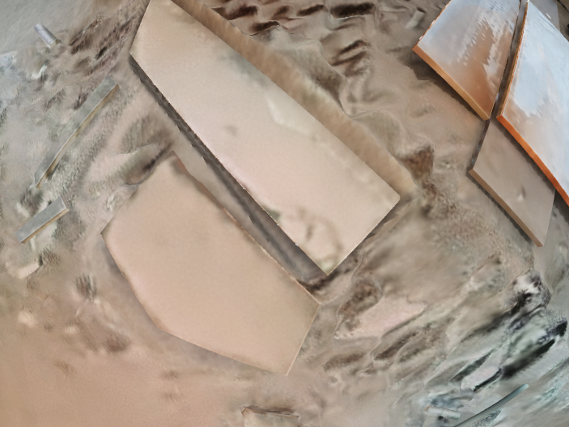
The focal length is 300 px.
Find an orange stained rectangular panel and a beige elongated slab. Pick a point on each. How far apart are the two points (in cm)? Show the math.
Orange stained rectangular panel: at (486, 25), depth ~ 30.5 cm
Beige elongated slab: at (250, 111), depth ~ 24.6 cm
Offset across the image ~ 31.6 cm
Depth offset = 30.5 - 24.6 = 5.9 cm
Straight-line distance = sqrt(offset across the image**2 + depth offset**2) = sqrt(31.6**2 + 5.9**2) = 32.1 cm
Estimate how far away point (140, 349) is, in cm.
23.3
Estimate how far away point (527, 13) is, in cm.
35.2
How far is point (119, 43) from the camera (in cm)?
25.8
